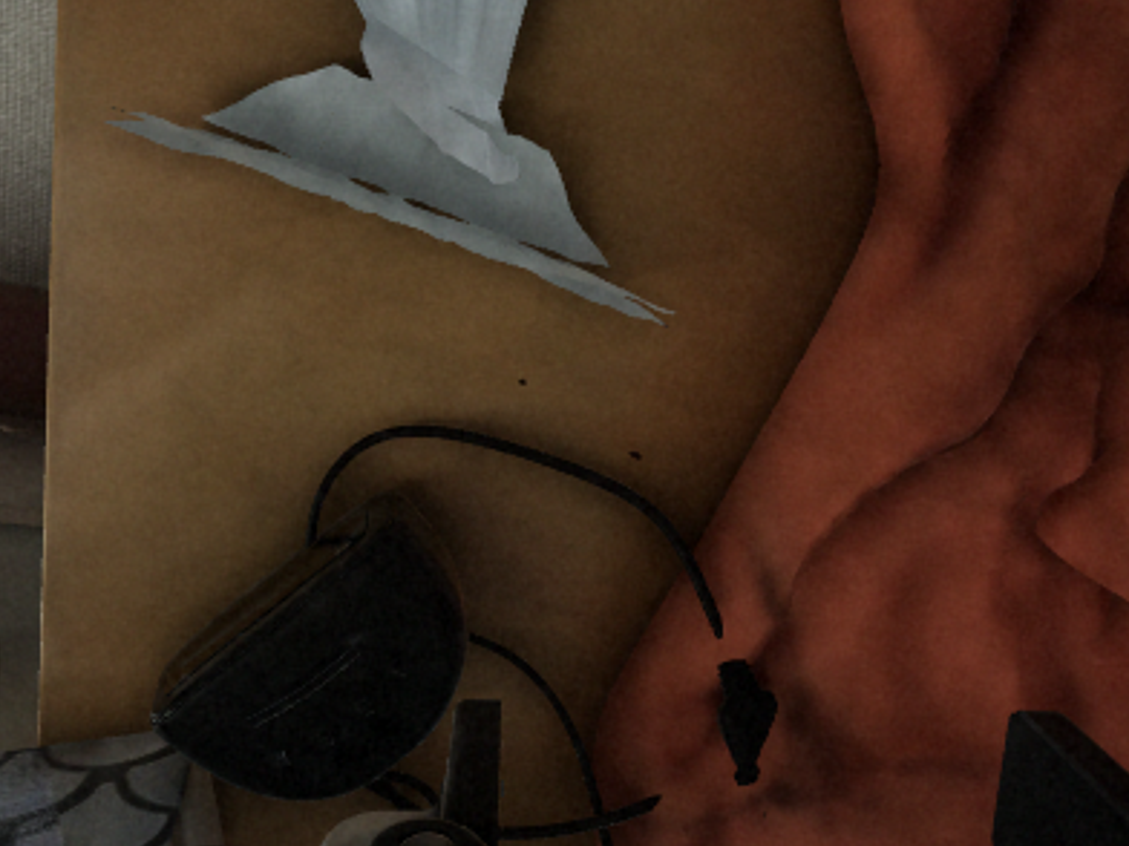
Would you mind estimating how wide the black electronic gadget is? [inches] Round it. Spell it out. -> Four inches.
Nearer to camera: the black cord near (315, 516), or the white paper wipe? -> The white paper wipe.
